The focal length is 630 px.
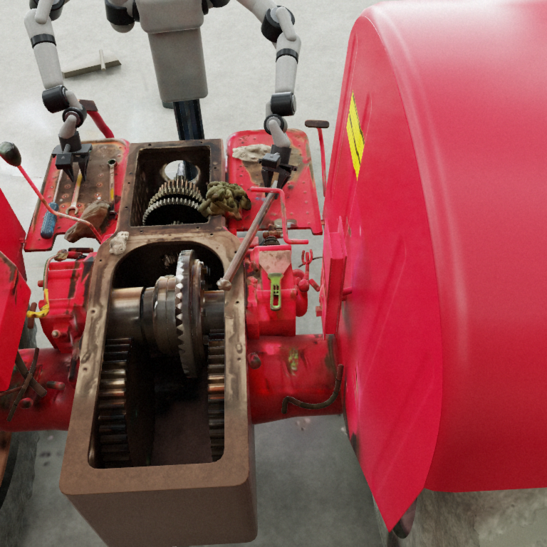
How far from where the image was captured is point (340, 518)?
6.726 ft

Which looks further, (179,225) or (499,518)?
(179,225)

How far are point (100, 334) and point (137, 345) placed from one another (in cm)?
16.2

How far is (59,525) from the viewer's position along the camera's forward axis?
2055 mm

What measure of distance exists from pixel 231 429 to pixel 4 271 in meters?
0.592

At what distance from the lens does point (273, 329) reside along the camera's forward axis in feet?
5.086

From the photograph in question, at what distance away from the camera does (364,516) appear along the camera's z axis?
2052 millimetres

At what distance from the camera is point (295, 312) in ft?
4.970

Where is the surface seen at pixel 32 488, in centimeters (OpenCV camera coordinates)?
(-79.4, 70.9, 206.2)

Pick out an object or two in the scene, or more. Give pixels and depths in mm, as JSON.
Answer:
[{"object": "long red lever", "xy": [14, 156], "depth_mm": 1370}, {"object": "green handled scraper", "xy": [275, 275], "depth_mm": 1523}, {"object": "green rag", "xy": [218, 201], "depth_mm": 1677}, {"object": "pry bar", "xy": [225, 283], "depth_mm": 1471}, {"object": "red bent lever", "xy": [285, 238], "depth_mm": 1594}, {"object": "oval pedal", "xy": [322, 123], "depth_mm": 1862}]

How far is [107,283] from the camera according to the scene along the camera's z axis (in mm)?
1542

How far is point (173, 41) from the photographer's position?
201.9 centimetres

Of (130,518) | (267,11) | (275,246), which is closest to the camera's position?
(130,518)

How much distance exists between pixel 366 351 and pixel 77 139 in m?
1.063

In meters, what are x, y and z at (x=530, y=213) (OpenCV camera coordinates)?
(0.322, -0.075, 0.785)

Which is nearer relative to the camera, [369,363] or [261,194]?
[369,363]

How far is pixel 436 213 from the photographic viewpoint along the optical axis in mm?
798

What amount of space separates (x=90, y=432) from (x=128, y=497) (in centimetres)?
15.7
